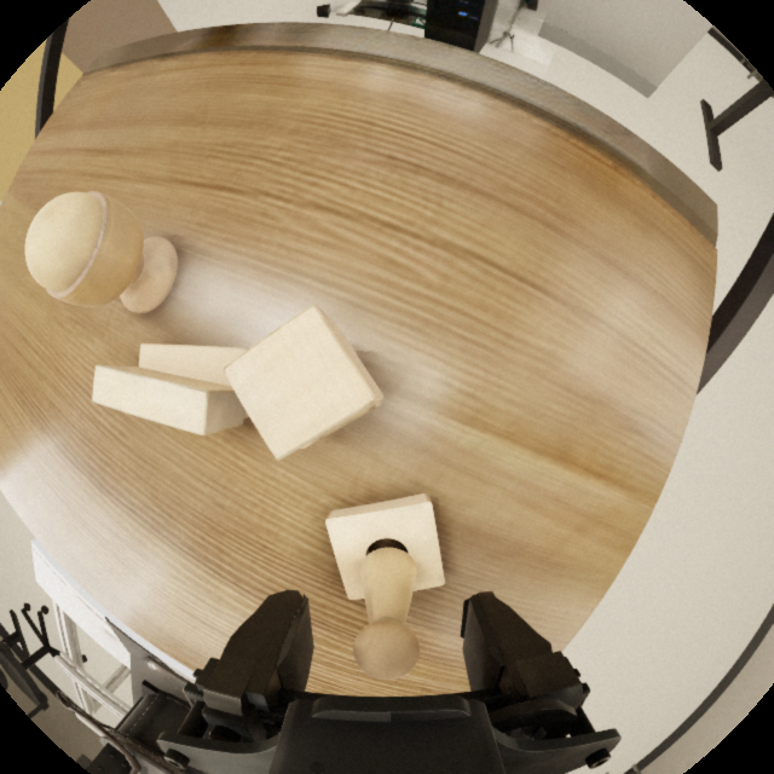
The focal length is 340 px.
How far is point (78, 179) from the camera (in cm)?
14.1
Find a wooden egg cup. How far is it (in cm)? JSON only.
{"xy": [150, 272], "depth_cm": 12.9}
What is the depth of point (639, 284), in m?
0.137
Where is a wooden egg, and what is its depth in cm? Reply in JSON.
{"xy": [68, 242], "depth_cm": 7.2}
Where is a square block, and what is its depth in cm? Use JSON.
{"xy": [373, 520], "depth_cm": 13.1}
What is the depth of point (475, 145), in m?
0.137
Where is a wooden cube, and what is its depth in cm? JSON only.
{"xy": [317, 380], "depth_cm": 8.1}
